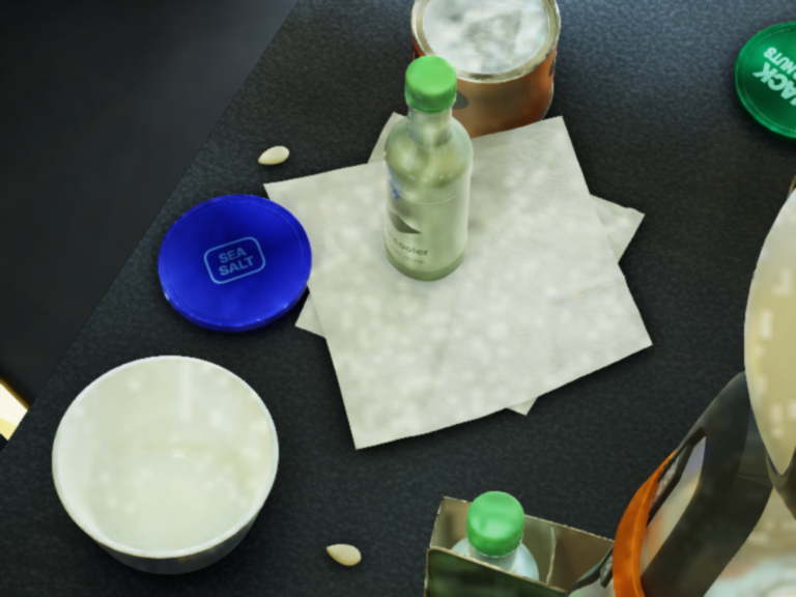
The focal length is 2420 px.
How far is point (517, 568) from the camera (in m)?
1.136
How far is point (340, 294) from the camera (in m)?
1.343
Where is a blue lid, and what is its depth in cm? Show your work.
Location: (211, 280)
Opposite edges: (157, 263), (311, 263)
Size in pixels = 311 − 157 = 154 px
Real size ≈ 8.7 cm
Depth = focal length × real size ÷ size in pixels = 2420 × 8.7 ÷ 154 = 136.7 cm
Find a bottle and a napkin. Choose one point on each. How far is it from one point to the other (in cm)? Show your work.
Bottle: pixel (420, 239), depth ≈ 131.2 cm
Napkin: pixel (524, 278), depth ≈ 134.8 cm
Difference in the image plane ≈ 6.2 cm
Depth difference = 134.8 − 131.2 = 3.6 cm
Straight-line distance = √(difference in the image plane² + depth difference²) = √(6.2² + 3.6²) = 7.2 cm
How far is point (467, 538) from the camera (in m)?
1.107
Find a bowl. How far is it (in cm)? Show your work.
Location: (187, 459)
Opposite edges: (94, 540), (239, 378)
Size in pixels = √((239 − 94)² + (540 − 378)²) = 217 px
Real size ≈ 11.5 cm
Depth = focal length × real size ÷ size in pixels = 2420 × 11.5 ÷ 217 = 128.2 cm
